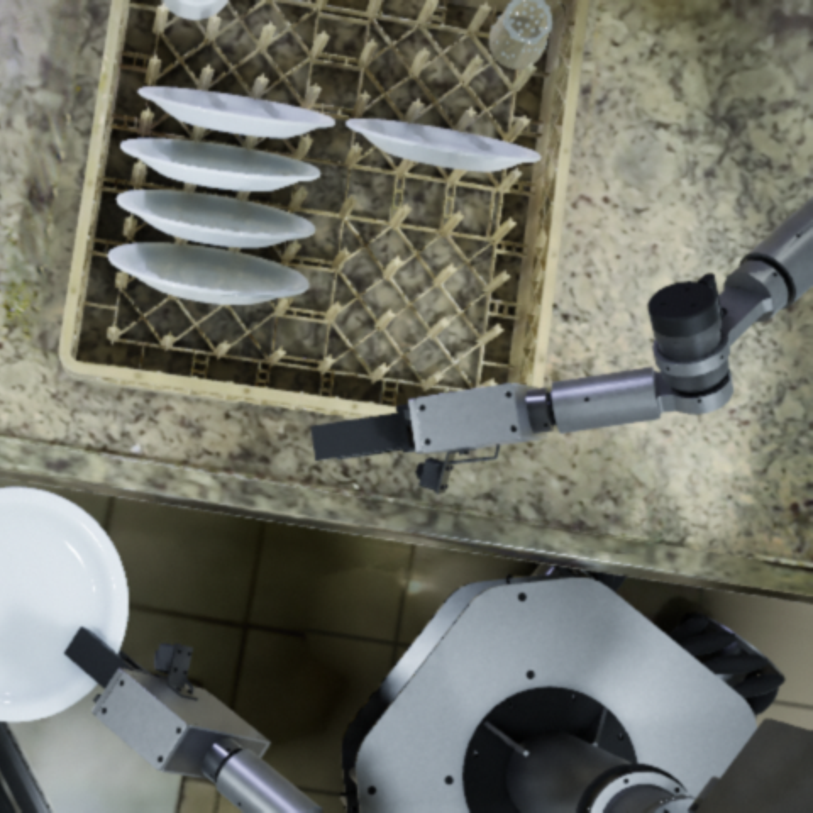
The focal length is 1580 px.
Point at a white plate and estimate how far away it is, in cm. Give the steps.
Location: (9, 564)
Opposite edges: (15, 487), (15, 721)
Size in pixels = 721 - 487 = 234 px
Real size ≈ 20.4 cm
Depth = focal length * real size / size in pixels = 1580 * 20.4 / 234 = 137.7 cm
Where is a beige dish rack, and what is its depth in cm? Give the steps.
Location: (532, 341)
Opposite edges: (86, 163), (561, 221)
Size in pixels = sqrt((561 - 86)^2 + (221 - 163)^2) = 479 px
Real size ≈ 49.8 cm
Depth = focal length * real size / size in pixels = 1580 * 49.8 / 479 = 164.3 cm
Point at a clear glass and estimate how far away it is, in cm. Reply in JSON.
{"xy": [525, 39], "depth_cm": 165.7}
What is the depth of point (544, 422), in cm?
125.8
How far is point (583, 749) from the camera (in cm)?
202.9
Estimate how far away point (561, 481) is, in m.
1.727
